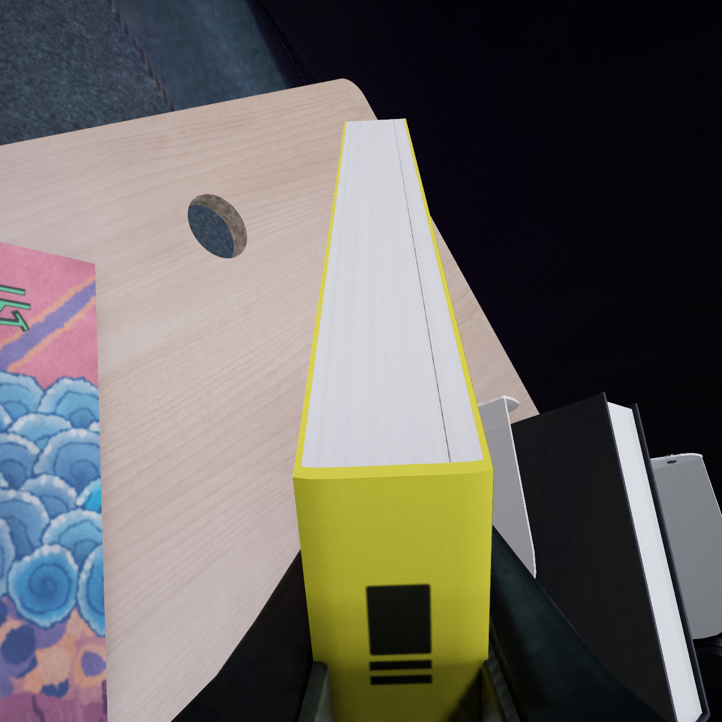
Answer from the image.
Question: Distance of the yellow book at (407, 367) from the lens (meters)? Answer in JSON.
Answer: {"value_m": 0.071}

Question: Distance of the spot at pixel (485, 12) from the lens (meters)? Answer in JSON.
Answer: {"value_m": 1.425}

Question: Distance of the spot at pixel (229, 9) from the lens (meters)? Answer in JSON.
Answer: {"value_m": 1.710}

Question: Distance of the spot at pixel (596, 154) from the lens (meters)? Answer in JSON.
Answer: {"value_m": 1.361}

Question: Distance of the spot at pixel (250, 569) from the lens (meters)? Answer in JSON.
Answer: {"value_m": 0.461}

